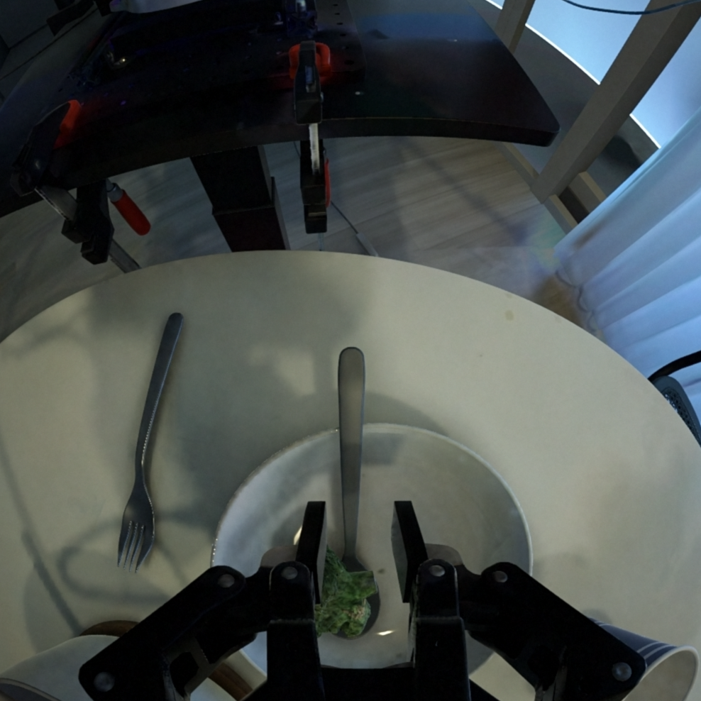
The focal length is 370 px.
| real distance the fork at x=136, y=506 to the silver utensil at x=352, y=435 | 17.3cm |
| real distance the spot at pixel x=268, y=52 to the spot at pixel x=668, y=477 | 49.4cm |
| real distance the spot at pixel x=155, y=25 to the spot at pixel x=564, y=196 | 144.7cm |
